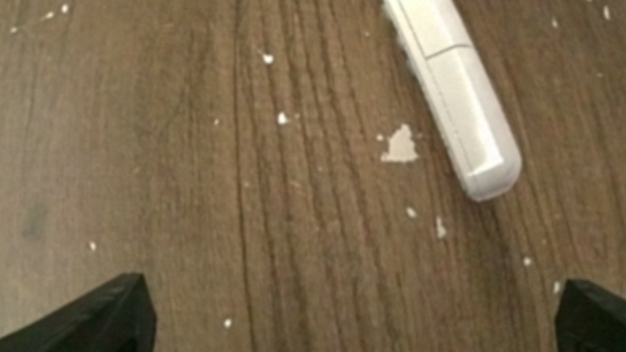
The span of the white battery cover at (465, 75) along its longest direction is 3.7 centimetres.
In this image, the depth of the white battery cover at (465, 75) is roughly 11.3 centimetres.
